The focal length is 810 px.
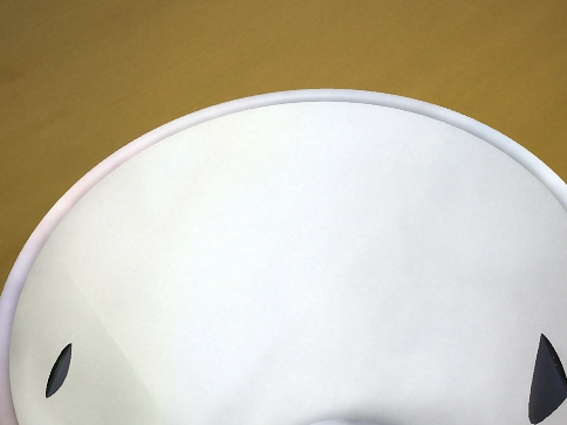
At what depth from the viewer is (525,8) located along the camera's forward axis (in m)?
0.504

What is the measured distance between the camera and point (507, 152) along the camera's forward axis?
130 millimetres

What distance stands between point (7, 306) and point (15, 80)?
0.374 metres

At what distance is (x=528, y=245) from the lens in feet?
0.441

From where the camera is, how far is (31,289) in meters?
0.126

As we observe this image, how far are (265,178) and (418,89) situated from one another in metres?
0.319

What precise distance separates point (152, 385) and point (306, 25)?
367 millimetres

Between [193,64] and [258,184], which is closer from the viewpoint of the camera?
[258,184]

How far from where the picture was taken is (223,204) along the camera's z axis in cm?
15.7

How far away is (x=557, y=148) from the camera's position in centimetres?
42.7

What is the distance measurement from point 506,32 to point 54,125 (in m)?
0.272

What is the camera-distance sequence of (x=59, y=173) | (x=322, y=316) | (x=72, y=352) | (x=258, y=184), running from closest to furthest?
(x=72, y=352) < (x=258, y=184) < (x=322, y=316) < (x=59, y=173)

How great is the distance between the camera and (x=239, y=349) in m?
0.183

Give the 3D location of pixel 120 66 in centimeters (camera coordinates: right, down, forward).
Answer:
(-9.5, -8.5, 47.3)

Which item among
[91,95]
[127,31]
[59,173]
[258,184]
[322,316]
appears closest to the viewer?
[258,184]

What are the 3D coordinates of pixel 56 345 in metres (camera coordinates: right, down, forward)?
(-0.037, 0.022, 0.132)

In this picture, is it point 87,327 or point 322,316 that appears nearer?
point 87,327

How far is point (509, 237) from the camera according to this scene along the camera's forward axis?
0.456 feet

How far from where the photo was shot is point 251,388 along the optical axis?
0.193 m

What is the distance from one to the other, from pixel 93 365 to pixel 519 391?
78 millimetres

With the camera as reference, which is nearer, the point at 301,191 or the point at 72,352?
the point at 72,352

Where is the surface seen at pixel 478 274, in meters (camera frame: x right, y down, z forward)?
(0.037, 0.012, 0.152)

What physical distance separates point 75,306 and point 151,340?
0.026 m
